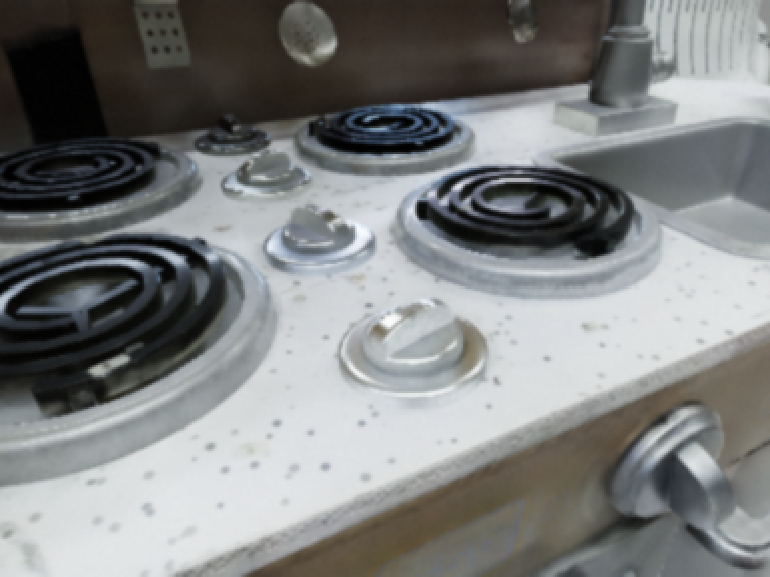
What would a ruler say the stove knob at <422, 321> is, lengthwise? Approximately 1.4 in.
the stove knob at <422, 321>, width Approximately 0.9 in.
